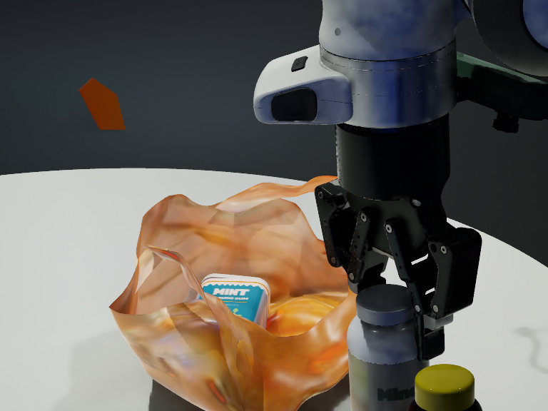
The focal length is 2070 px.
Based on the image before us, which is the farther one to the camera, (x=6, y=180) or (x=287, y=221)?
(x=6, y=180)

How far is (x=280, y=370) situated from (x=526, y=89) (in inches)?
11.50

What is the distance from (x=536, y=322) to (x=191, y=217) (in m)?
0.285

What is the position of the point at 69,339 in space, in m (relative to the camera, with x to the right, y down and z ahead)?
(-0.163, 0.107, 1.654)

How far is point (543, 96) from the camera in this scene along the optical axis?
1358 millimetres

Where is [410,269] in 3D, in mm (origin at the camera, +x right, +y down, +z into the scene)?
(90, 42, 1368)

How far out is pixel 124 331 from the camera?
59.92 inches

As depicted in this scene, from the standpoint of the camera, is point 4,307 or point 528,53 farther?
point 4,307

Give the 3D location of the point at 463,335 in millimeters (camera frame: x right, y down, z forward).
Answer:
(149, 102, 1628)

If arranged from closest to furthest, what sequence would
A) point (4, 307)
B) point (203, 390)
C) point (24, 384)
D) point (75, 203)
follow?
1. point (203, 390)
2. point (24, 384)
3. point (4, 307)
4. point (75, 203)

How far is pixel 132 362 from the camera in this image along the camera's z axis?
1.614 m

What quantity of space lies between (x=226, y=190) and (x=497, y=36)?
0.713 m

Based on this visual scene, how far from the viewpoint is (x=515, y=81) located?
1.358 m

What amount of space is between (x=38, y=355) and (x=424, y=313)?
386 mm

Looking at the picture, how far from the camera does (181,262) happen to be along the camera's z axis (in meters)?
1.461

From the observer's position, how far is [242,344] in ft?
4.838

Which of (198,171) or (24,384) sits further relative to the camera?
(198,171)

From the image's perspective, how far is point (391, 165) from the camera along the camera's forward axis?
4.364 ft

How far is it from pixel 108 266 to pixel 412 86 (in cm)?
53.9

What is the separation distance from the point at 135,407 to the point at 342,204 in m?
0.251

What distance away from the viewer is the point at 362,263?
1.411 m

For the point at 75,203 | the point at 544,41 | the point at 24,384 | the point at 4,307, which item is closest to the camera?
the point at 544,41

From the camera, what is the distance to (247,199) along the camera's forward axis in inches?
65.09
